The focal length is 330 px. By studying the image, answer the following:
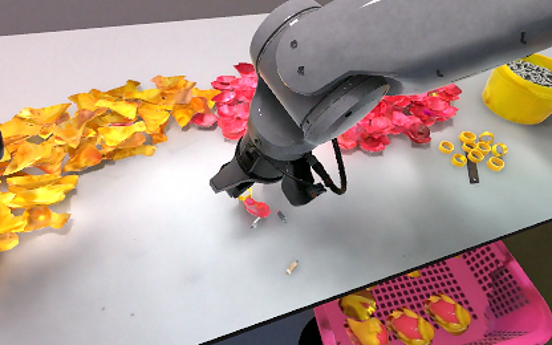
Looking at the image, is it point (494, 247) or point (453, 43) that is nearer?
point (453, 43)

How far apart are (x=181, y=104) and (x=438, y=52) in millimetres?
476

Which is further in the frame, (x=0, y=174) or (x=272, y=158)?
(x=0, y=174)

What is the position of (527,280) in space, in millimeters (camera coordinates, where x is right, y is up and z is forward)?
(420, -180, 535)

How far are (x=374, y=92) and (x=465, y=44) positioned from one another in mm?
63

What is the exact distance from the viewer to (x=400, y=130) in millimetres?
632

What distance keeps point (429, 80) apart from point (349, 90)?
0.171 ft

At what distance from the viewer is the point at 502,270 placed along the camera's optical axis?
0.57m

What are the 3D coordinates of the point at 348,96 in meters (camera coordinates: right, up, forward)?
(0.051, 0.054, 0.229)

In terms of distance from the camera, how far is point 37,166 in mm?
532

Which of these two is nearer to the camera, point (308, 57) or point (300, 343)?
point (308, 57)

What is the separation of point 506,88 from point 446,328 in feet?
1.58

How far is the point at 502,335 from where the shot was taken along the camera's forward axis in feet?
1.75

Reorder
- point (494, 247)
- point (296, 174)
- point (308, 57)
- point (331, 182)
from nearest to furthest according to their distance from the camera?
point (308, 57) < point (331, 182) < point (296, 174) < point (494, 247)

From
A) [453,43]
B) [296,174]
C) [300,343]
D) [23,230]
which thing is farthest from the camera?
[300,343]

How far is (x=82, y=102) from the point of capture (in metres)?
0.60

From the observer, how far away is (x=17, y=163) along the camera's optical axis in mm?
512

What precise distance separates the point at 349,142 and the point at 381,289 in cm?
27.7

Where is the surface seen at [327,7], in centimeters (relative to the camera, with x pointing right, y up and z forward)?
(3.4, 10.9, 21.6)

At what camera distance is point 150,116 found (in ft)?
1.99

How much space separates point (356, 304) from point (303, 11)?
478 mm

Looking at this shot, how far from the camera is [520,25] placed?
0.18 meters

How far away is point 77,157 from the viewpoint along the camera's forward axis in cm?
52.8
